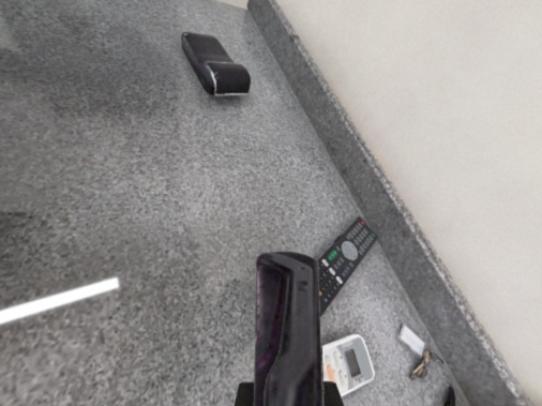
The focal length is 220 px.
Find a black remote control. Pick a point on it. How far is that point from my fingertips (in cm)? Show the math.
Where the fingertips would meet: pixel (286, 392), depth: about 11.9 cm
Black remote control: pixel (349, 242), depth: about 35.9 cm
Ahead = object depth - fingertip depth = 35.9 - 11.9 = 24.0 cm
Right of the fingertips: about 11.4 cm
Down from the fingertips: about -4.2 cm
Distance = sqrt(ahead^2 + right^2 + down^2) = sqrt(24.0^2 + 11.4^2 + (-4.2)^2) = 26.9 cm
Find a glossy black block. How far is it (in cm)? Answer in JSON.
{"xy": [289, 401], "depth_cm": 8.4}
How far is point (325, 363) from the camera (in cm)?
26.4
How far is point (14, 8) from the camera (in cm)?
33.9
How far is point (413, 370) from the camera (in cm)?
31.6
